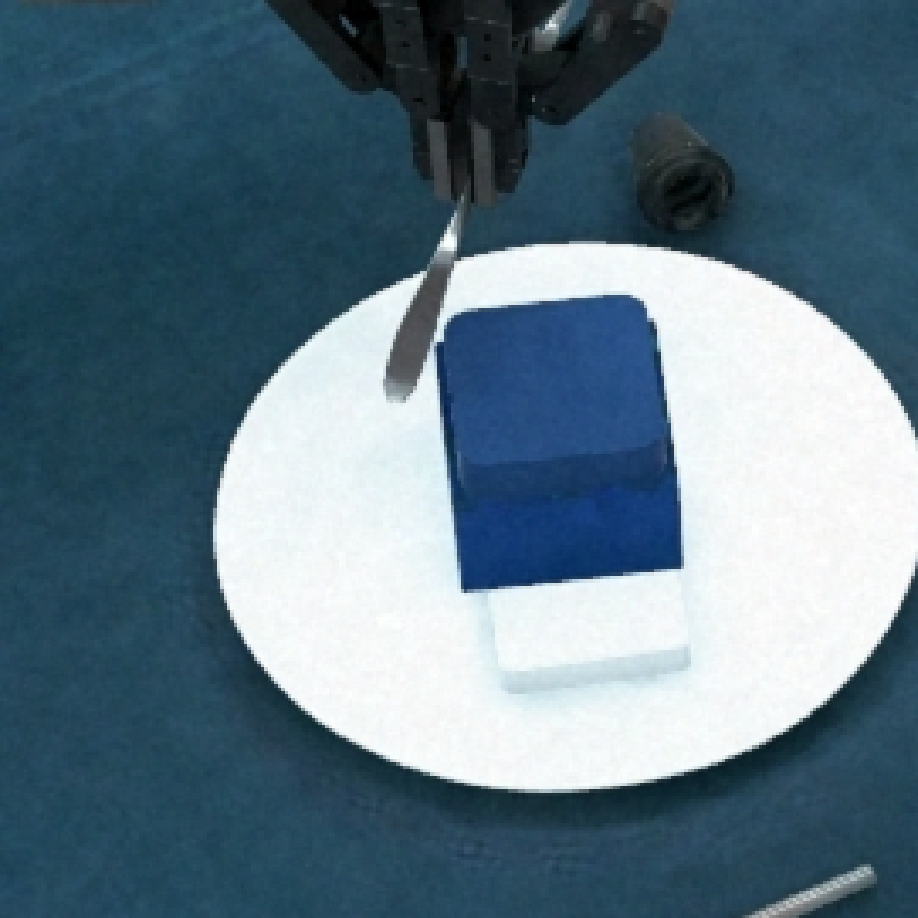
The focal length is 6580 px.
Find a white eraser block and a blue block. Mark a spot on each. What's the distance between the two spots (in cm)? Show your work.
White eraser block: at (624, 631), depth ~ 190.0 cm
Blue block: at (587, 408), depth ~ 190.1 cm
Offset in the image plane ~ 6.5 cm
Depth offset = 190.1 - 190.0 = 0.1 cm
Distance = sqrt(offset in the image plane**2 + depth offset**2) = sqrt(6.5**2 + 0.1**2) = 6.5 cm
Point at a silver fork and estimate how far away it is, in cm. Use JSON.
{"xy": [408, 374], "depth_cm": 189.0}
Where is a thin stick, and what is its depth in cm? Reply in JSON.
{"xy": [862, 879], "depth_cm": 184.7}
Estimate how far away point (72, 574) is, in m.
1.954
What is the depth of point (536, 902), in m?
1.860
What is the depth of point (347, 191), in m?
2.041
